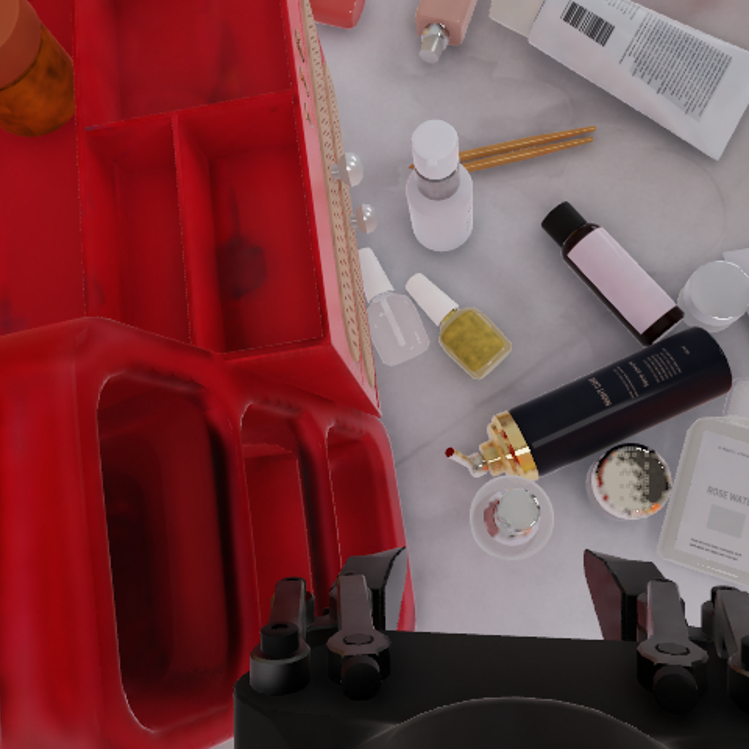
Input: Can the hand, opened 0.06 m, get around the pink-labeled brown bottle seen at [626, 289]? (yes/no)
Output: Yes
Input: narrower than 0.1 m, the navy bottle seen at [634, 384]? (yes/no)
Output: Yes
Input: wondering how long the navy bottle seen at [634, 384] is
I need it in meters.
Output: 0.117 m
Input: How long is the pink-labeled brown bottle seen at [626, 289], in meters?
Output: 0.080 m
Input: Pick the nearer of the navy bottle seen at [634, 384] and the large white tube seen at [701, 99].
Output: The navy bottle
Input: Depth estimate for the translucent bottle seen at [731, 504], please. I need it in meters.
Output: 0.399 m
